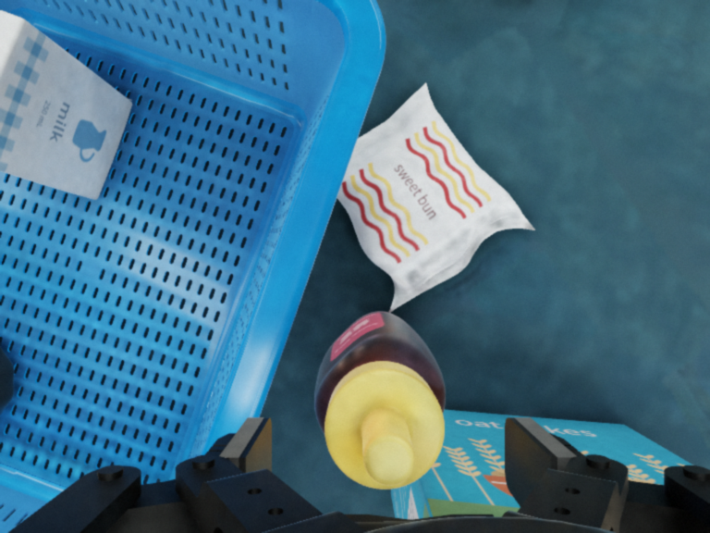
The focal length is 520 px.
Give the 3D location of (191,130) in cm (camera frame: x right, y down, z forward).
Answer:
(-10.0, -8.4, 31.9)

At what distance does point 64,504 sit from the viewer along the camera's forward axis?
0.097 m

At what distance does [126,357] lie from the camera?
31.8cm

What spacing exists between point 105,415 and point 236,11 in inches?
9.56

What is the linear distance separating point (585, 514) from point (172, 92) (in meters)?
0.315

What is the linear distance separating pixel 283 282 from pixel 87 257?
0.170m

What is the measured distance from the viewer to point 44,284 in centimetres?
31.9

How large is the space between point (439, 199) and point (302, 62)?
103 mm

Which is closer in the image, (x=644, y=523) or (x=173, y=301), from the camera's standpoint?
(x=644, y=523)

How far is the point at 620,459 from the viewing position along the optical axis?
0.253 metres

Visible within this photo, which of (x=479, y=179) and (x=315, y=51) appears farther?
(x=479, y=179)

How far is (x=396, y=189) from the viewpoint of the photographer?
0.288m

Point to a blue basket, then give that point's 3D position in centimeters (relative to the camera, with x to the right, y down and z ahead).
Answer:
(231,375), at (-5.1, 4.5, 21.7)

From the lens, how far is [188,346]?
1.042 feet

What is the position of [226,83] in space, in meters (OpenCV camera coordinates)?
(-0.078, -0.111, 0.315)

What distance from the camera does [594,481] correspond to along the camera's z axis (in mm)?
95

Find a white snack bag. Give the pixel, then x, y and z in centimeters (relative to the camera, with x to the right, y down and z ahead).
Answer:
(398, 174), at (2.5, -5.1, 29.1)

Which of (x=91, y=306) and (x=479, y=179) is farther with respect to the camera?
(x=91, y=306)

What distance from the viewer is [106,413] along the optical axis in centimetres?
31.8
